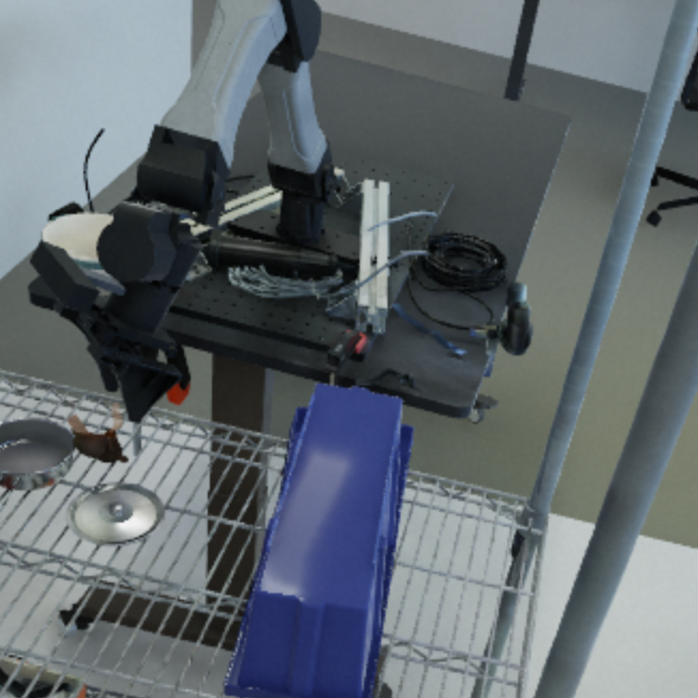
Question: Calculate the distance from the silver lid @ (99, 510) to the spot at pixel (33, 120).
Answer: 1.95 m

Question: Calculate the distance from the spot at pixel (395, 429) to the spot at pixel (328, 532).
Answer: 0.18 m

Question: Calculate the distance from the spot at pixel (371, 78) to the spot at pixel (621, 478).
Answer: 1.86 m

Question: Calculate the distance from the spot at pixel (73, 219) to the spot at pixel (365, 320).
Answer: 0.41 m

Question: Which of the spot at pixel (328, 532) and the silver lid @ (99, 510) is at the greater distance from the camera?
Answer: the silver lid @ (99, 510)

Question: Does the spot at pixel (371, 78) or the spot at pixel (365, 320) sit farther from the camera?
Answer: the spot at pixel (371, 78)

